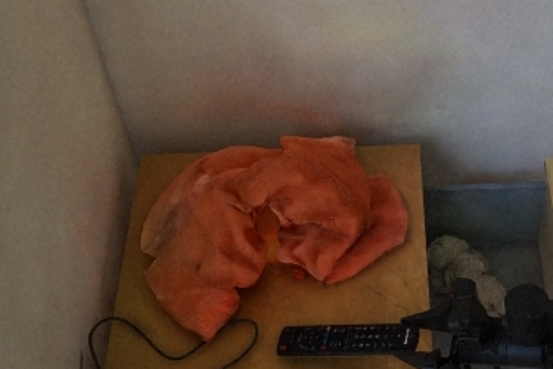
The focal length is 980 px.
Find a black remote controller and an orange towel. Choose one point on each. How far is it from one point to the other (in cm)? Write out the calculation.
Black remote controller: at (360, 340), depth ~ 136.3 cm
Orange towel: at (193, 214), depth ~ 143.8 cm
Offset across the image ~ 30.8 cm
Depth offset = 143.8 - 136.3 = 7.5 cm
Straight-line distance = sqrt(offset across the image**2 + depth offset**2) = sqrt(30.8**2 + 7.5**2) = 31.7 cm
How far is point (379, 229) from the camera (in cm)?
154.7
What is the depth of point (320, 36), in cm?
155.4
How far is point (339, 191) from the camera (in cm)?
150.4
